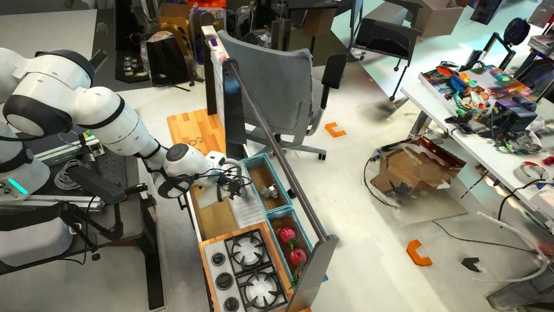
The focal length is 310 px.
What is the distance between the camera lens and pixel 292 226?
1030 millimetres

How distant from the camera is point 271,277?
1.044 metres

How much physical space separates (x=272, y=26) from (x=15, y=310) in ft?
6.901

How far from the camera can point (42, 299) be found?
4.874 ft

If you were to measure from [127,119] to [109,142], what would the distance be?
69 millimetres

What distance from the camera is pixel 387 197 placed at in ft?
6.508

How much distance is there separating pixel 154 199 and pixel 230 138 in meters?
0.375

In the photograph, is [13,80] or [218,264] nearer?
[13,80]

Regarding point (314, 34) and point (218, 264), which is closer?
point (218, 264)

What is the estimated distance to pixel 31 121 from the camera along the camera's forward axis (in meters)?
0.616

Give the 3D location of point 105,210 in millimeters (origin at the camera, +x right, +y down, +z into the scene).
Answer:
(-578, 185, 1032)

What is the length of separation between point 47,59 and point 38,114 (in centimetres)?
13.9

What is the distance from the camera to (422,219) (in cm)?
189.7

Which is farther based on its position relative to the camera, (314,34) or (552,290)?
(314,34)

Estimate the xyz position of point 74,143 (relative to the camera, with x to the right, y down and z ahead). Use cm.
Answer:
(-76.2, -4.8, 114.9)

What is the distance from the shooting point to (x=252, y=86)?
146.7cm

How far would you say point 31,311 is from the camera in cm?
144.9
